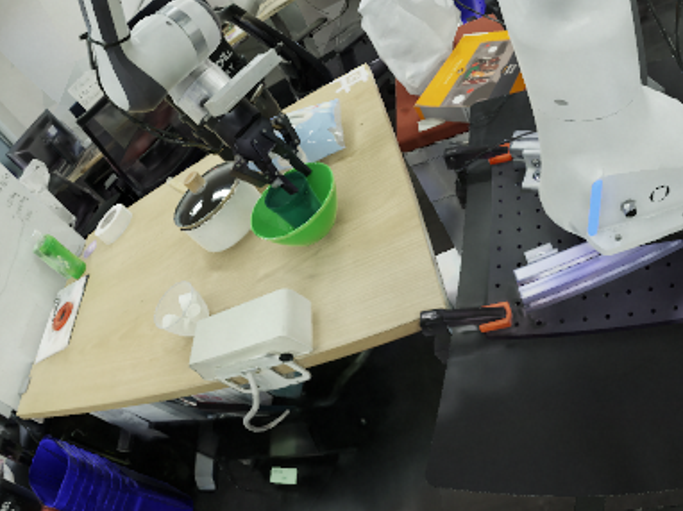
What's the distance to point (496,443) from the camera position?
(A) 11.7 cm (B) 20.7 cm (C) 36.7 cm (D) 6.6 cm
C
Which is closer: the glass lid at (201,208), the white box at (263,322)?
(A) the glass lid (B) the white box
B
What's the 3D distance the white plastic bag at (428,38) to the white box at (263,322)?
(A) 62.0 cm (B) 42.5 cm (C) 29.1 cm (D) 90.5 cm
D
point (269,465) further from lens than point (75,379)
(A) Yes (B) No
A
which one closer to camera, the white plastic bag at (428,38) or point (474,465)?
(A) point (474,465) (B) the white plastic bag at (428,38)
A
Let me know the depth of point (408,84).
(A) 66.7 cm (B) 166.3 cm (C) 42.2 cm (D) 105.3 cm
D
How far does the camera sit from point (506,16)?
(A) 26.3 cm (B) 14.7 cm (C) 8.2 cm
A
